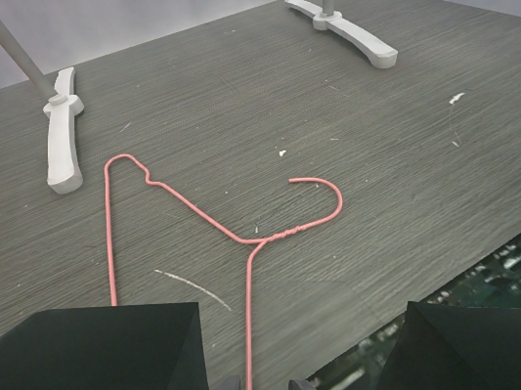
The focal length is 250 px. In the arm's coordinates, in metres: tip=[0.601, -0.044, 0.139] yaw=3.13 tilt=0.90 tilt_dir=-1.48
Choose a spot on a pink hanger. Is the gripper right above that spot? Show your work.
Pink hanger: pixel (248, 325)
Where the gripper would land: (273, 377)
Offset right in the picture ≈ -0.015 m
Offset up in the picture ≈ 0.030 m
Picture right, in the arm's axes = (cos(yaw), sin(yaw)) = (cos(3.13), sin(3.13)) = (-1.000, 0.012)
Picture up, in the arm's axes = (-sin(yaw), cos(yaw)) = (-0.012, -1.000)
Move = offset right × picture right + offset up × picture up = -0.015 × (-1.000, 0.012) + 0.030 × (-0.012, -1.000) = (0.015, -0.030) m
Target = tip + move = (0.601, -0.044) + (0.015, -0.030) = (0.616, -0.074) m
Length of the move = √(0.015² + (-0.030)²) = 0.034 m
Lined up (within 0.02 m)? 0.034 ≥ 0.02, so no
